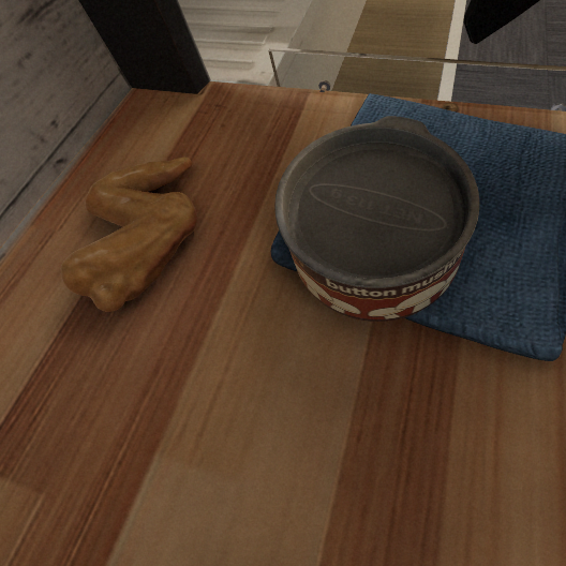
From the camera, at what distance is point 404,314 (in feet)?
0.462

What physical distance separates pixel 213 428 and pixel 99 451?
39 millimetres

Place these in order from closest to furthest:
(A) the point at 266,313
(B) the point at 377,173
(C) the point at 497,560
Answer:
(C) the point at 497,560 < (B) the point at 377,173 < (A) the point at 266,313

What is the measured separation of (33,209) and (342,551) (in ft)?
0.647

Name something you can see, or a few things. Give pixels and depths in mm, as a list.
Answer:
- yellow brown chicken wing (166, 224): 169 mm

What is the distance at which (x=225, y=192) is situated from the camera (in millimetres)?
192

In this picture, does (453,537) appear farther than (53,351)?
No

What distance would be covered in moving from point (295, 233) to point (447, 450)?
8.2 centimetres

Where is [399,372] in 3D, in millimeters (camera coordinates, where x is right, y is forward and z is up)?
(41, 144, -28)

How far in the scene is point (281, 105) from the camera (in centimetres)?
21.1

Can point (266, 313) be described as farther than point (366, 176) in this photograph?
Yes

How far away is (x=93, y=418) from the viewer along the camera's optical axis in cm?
16.1

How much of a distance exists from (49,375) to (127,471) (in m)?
0.050

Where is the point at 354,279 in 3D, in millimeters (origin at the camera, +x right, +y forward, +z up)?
(21, 119, 3)

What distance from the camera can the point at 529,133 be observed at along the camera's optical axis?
0.529 feet

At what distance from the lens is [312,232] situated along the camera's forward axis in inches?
5.41

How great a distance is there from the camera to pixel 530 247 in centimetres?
14.2

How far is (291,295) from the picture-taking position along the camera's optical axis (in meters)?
0.164
